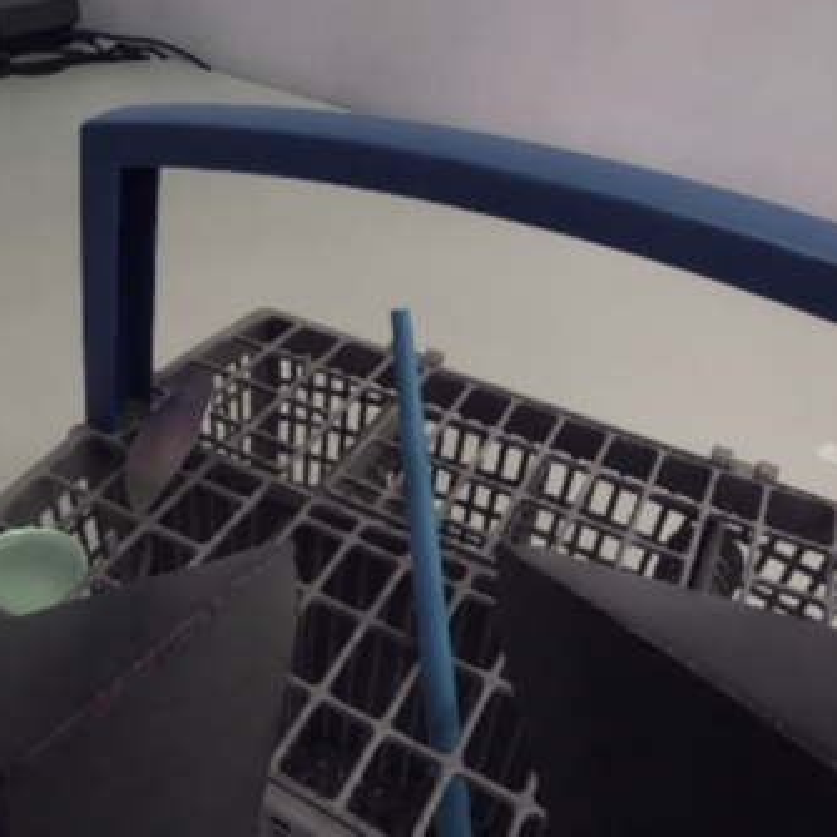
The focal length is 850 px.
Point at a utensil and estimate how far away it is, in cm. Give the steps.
Location: (156, 439)
Opposite edges: (128, 496), (205, 380)
Apparent size = √((205 - 128)² + (496 - 380)²) = 139 px
True size ≈ 3.4 cm
Depth = focal length × true size / apparent size = 850 × 3.4 / 139 = 20.8 cm
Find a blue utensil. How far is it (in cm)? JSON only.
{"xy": [412, 427], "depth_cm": 16.0}
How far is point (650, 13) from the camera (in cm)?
65.5
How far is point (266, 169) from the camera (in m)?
0.166
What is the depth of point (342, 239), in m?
0.612
